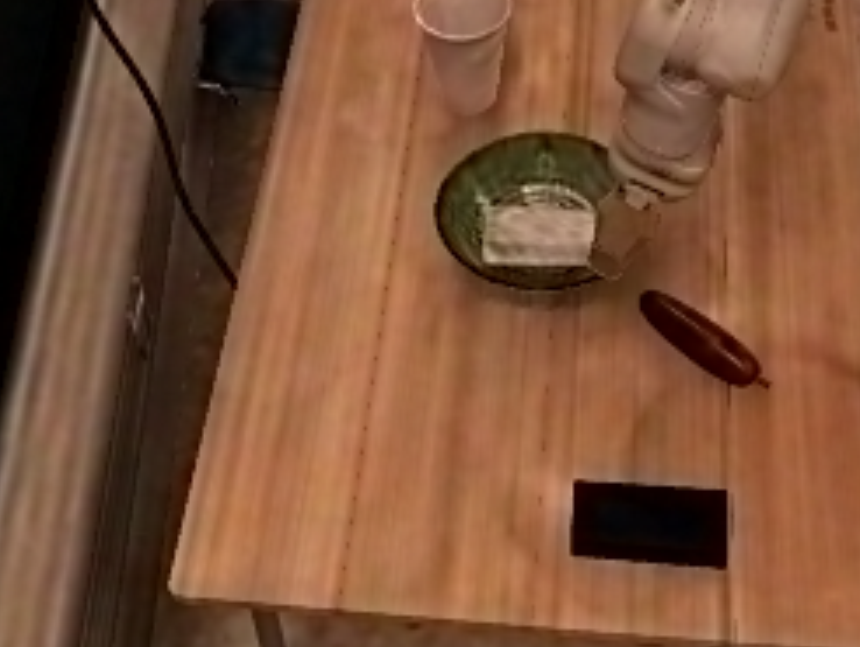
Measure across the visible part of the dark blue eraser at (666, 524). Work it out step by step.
Actual size: about 12.3 cm
Endpoints: (573, 517), (726, 529)
Apparent size = sqrt((726 - 573)^2 + (529 - 517)^2) = 153 px
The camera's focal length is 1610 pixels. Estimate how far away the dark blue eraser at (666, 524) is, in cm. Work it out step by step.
Distance from the camera = focal length * actual size / apparent size = 1610 * 12.3 / 153 = 129.4 cm
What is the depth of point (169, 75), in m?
1.794
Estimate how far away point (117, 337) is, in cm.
154.2
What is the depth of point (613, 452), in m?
1.388
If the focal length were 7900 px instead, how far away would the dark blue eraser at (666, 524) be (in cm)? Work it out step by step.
Distance from the camera = focal length * actual size / apparent size = 7900 * 12.3 / 153 = 635.1 cm
